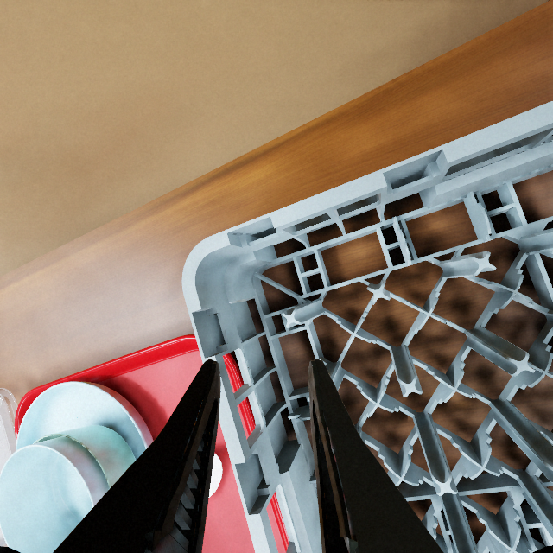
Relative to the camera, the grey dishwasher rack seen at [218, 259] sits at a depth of twenty-two centimetres.
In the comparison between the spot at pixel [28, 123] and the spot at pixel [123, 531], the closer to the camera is the spot at pixel [123, 531].
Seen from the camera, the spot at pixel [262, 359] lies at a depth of twenty-nine centimetres.
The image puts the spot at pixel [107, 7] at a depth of fifteen centimetres.
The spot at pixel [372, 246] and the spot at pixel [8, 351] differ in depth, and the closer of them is the spot at pixel [372, 246].
